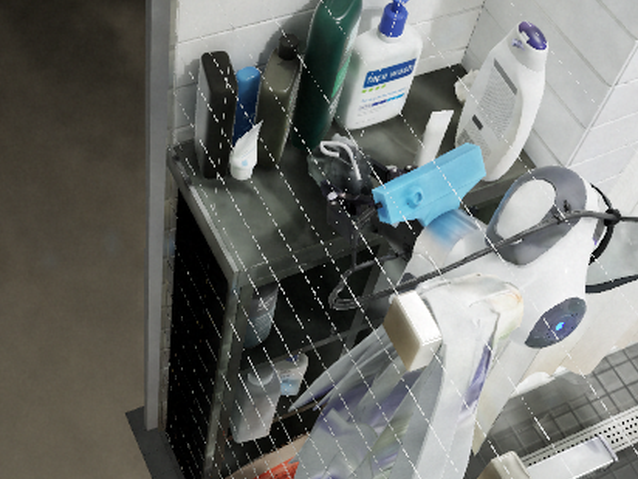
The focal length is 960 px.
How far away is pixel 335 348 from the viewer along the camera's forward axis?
154.0cm

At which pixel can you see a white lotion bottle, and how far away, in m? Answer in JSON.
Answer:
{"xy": [511, 107], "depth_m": 1.191}

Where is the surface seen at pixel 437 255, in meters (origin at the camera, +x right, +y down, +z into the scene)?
(0.126, 0.017, 1.036)

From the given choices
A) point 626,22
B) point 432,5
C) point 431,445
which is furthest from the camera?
point 432,5

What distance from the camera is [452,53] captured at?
138.5cm

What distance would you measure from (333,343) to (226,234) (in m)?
0.451

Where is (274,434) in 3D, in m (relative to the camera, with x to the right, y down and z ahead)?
(-0.087, 0.384, 1.882)

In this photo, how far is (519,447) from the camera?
210.4 centimetres

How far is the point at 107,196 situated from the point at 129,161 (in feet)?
0.404

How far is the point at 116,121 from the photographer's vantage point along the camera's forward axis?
8.314 feet

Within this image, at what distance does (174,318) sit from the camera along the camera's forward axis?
1.581 m

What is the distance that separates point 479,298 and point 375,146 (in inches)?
21.46

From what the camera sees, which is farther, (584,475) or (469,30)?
(469,30)

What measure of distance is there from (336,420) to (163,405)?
858 millimetres

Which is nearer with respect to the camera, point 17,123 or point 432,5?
point 432,5

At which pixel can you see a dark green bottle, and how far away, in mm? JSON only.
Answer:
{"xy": [327, 65], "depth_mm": 1139}

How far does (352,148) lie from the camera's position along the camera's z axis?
1.184m

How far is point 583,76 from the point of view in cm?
119.4

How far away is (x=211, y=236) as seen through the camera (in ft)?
3.898
